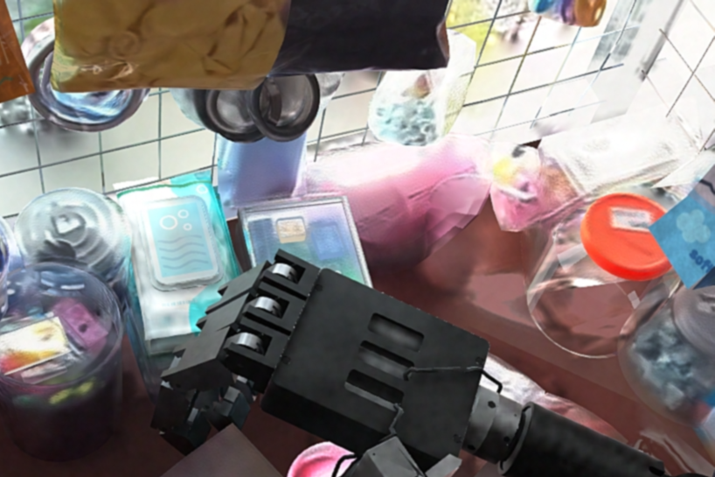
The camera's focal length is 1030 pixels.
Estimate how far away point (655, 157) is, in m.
1.081
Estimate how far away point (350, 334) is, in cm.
65.0
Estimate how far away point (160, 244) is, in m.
0.924
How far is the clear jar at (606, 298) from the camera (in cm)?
96.1
